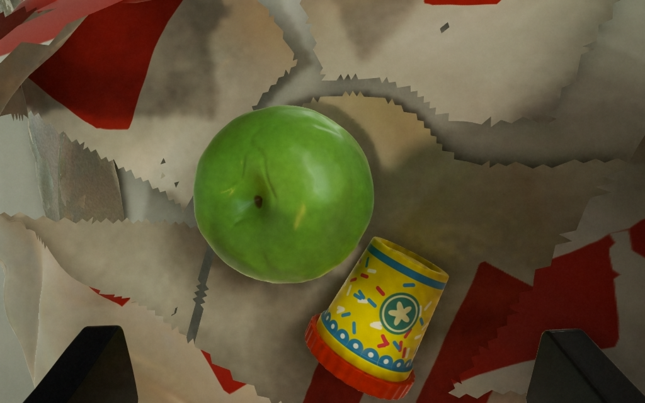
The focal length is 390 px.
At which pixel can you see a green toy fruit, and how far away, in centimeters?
(317, 204), 13.9 centimeters

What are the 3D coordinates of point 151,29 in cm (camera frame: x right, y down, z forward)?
(-8.5, -8.5, 19.3)

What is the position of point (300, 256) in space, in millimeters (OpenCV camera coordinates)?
(-8, 21, 145)

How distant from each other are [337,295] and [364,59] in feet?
0.347

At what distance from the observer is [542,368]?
7.9 cm

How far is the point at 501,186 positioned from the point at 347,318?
0.282ft

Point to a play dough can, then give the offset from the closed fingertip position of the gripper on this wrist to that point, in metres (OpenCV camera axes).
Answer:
(389, 296), offset (0.025, 0.008, 0.063)

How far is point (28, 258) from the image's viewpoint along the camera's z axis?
0.163 m

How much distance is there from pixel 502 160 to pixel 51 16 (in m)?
0.181

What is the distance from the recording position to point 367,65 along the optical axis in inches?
6.72

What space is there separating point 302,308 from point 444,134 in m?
0.119

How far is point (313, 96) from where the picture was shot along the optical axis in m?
0.212

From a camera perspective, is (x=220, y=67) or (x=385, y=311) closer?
(x=385, y=311)

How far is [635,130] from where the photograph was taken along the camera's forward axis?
6.27 inches

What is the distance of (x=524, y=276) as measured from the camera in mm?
175

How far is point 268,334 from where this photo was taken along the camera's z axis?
0.227m

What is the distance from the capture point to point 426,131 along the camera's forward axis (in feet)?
0.563

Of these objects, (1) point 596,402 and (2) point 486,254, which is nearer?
(1) point 596,402

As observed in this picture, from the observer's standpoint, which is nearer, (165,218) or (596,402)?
(596,402)
